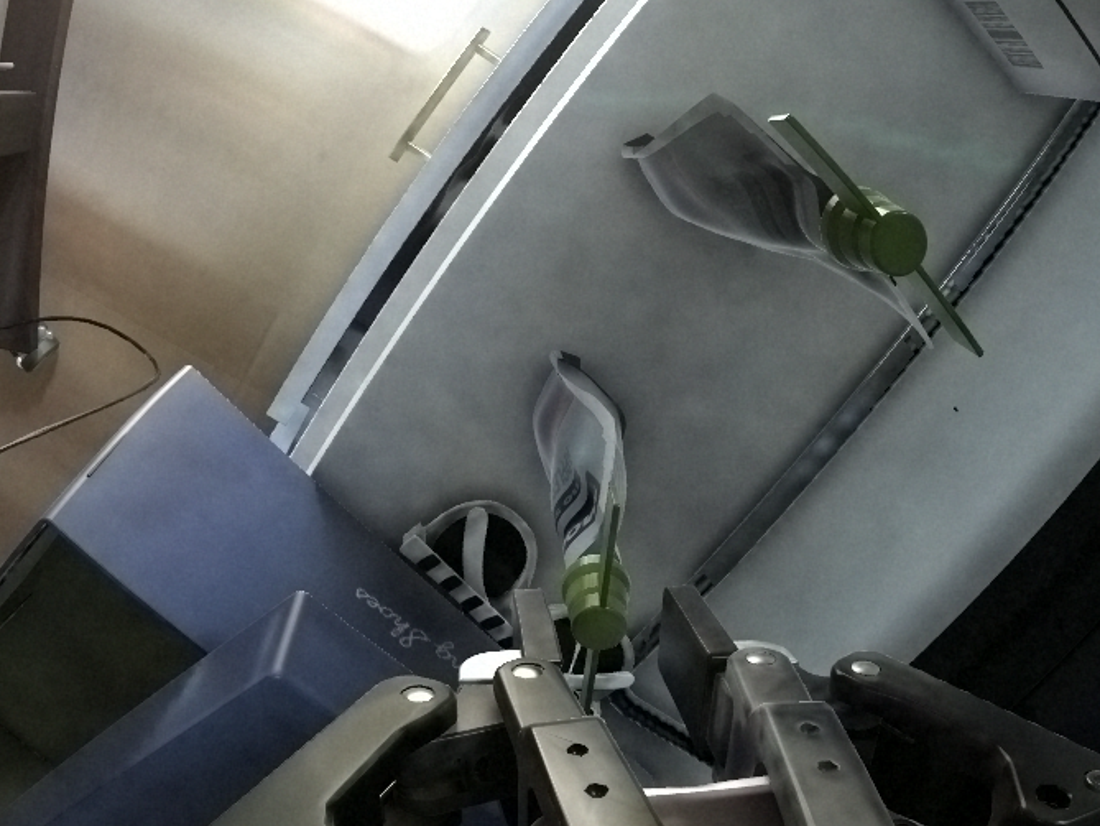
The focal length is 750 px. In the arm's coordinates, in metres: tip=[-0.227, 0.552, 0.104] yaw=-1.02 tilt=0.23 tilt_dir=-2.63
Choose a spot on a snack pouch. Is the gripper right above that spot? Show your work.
Snack pouch: at (584, 519)
Where the gripper would land: (596, 599)
Offset right in the picture ≈ 0.001 m
Offset up in the picture ≈ 0.007 m
Picture right, in the arm's axes = (cos(yaw), sin(yaw)) = (cos(-1.02), sin(-1.02)) = (0.523, -0.852)
Picture up, in the arm's axes = (-sin(yaw), cos(yaw)) = (0.852, 0.523)
Move = offset right × picture right + offset up × picture up = 0.001 × (0.523, -0.852) + 0.007 × (0.852, 0.523) = (0.006, 0.003) m
Goal = tip + move = (-0.227, 0.552) + (0.006, 0.003) = (-0.221, 0.555) m
Distance to move = √(0.006² + 0.003²) = 0.007 m
Lined up (within 0.02 m)? 0.007 < 0.02, so yes
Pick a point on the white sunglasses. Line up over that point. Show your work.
White sunglasses: at (472, 535)
Where the gripper would land: (596, 599)
Offset right in the picture ≈ -0.031 m
Offset up in the picture ≈ -0.042 m, after correcting for the viewing angle (in raw pixels, the point is above the landing spot)
Picture right, in the arm's axes = (cos(yaw), sin(yaw)) = (cos(-1.02), sin(-1.02)) = (0.523, -0.852)
Picture up, in the arm's axes = (-sin(yaw), cos(yaw)) = (0.852, 0.523)
Move = offset right × picture right + offset up × picture up = -0.031 × (0.523, -0.852) + (-0.042) × (0.852, 0.523) = (-0.052, 0.004) m
Goal = tip + move = (-0.227, 0.552) + (-0.052, 0.004) = (-0.279, 0.556) m
Distance to move = √((-0.052)² + 0.004²) = 0.052 m
Lined up before the move (within 0.02 m)? 0.052 ≥ 0.02, so no
